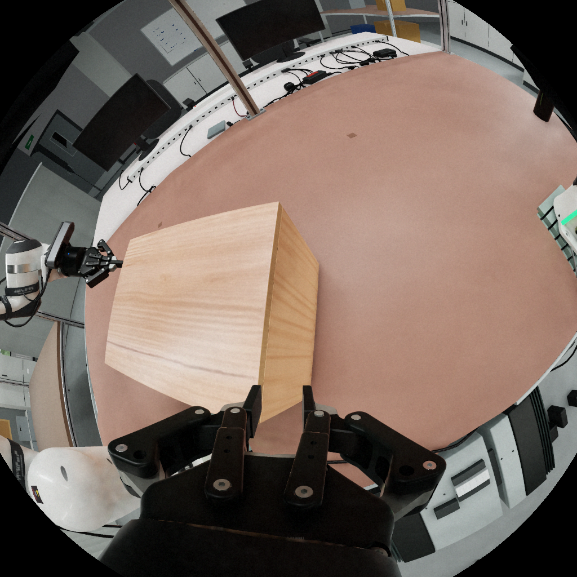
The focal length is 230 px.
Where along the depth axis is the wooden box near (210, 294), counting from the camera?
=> 265 mm.
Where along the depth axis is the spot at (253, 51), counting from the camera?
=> 815 mm.
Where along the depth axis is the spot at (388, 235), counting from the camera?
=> 418 mm.
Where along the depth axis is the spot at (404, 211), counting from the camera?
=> 418 mm.
